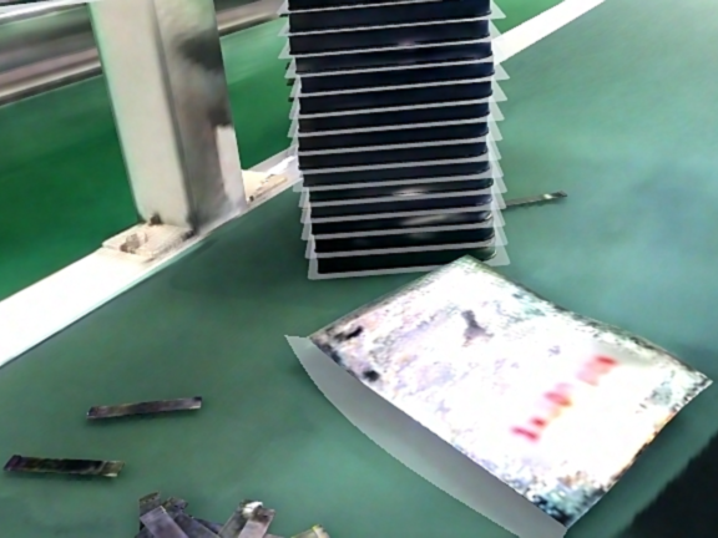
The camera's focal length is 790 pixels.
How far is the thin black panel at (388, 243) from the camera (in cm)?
39.9
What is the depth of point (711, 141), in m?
0.52
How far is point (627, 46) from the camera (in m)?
0.79
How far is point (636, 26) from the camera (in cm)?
87.9
